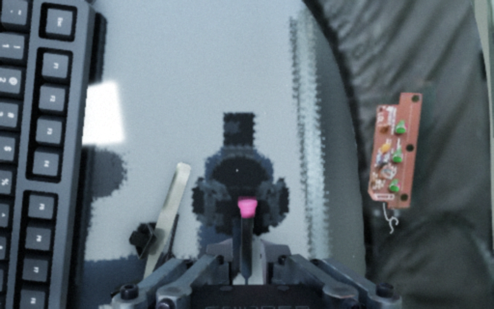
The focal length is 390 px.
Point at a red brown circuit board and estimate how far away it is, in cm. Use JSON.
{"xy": [383, 185], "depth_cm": 24.0}
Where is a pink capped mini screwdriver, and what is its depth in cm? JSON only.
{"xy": [246, 273], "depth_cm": 24.2}
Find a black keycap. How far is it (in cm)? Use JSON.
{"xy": [141, 248], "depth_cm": 24.2}
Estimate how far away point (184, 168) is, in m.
0.242
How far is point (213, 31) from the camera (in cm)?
23.9
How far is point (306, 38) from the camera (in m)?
0.241
